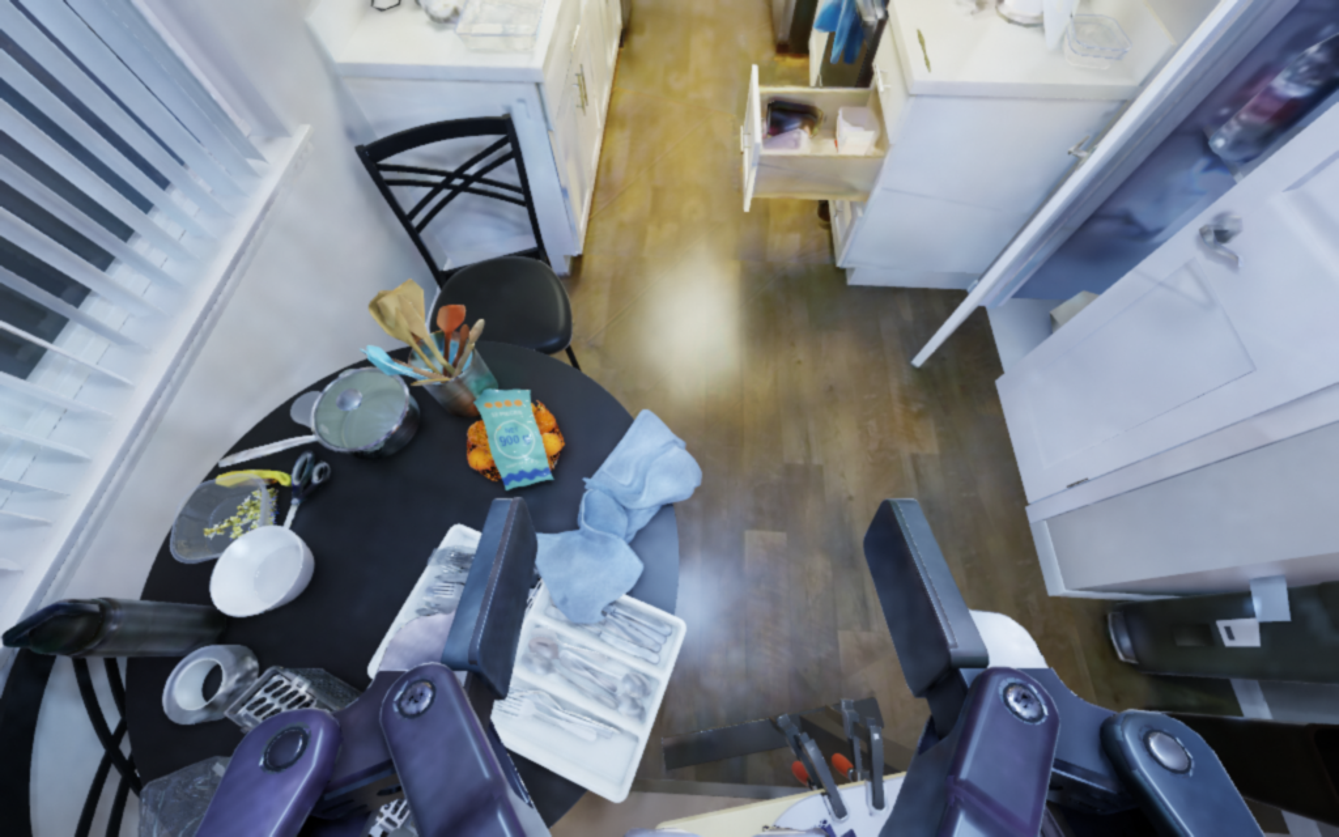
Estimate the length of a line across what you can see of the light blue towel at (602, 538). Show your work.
Actual size ≈ 41.6 cm
Edge pixels: (551, 598), (685, 442)
Size in the image = √((685 − 551)² + (598 − 442)²) = 206 px
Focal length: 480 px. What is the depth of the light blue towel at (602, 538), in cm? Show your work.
Depth = focal length × actual size ÷ size in the image = 480 × 41.6 ÷ 206 = 96.9 cm
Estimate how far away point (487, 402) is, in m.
1.049
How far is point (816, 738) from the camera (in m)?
1.292
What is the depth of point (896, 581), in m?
0.106
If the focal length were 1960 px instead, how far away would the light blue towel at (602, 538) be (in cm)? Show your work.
Depth = focal length × actual size ÷ size in the image = 1960 × 41.6 ÷ 206 = 395.8 cm
